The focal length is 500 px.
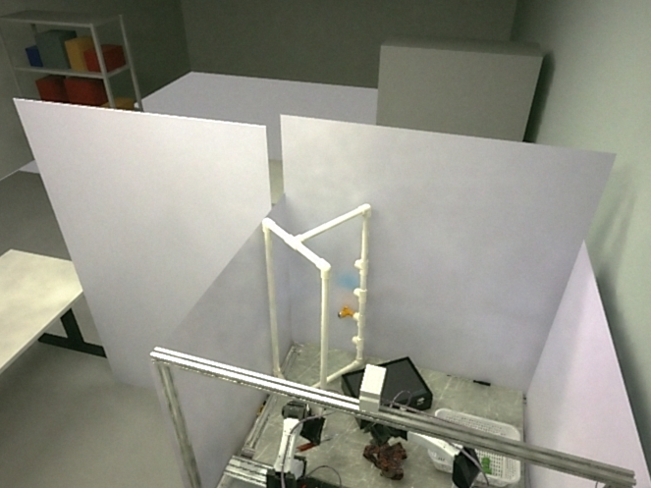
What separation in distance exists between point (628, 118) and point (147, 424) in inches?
117.57

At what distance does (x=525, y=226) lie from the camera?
1.899 m

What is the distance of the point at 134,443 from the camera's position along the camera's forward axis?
9.690 feet

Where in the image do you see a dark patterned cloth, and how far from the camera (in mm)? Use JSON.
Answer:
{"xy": [391, 459], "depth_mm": 1958}

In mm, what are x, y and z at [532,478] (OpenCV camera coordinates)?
(846, 958, 2006)

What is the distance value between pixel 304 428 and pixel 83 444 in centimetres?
182.9

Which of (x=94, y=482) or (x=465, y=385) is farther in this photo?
(x=94, y=482)

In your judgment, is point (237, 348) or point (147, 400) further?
point (147, 400)

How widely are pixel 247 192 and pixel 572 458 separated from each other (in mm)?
1592

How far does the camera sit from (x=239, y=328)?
1.908m

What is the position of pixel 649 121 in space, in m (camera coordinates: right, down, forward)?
(1.066, -0.404, 1.640)

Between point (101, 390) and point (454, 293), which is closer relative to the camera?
point (454, 293)

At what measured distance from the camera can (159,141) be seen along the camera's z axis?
217.7 cm

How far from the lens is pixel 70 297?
9.651 feet

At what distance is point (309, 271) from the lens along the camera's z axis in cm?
234.7

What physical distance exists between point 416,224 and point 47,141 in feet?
5.744

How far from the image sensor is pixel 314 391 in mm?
1206

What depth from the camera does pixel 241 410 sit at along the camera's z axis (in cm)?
208.1
